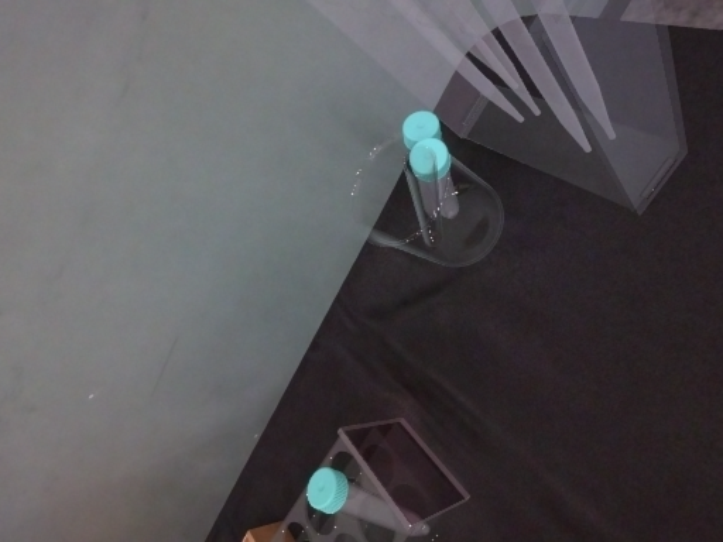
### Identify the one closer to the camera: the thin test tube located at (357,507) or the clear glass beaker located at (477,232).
thin test tube

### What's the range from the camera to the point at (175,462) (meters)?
0.792

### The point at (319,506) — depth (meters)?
0.225

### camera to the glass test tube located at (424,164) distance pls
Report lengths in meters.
0.210

